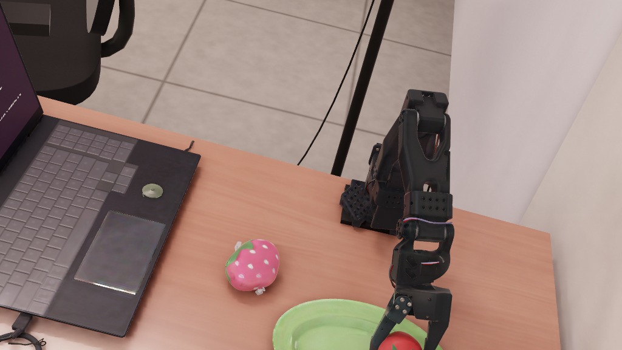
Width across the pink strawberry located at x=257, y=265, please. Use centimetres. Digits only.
6.3
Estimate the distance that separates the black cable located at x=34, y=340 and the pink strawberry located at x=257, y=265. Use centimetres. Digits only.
27.3
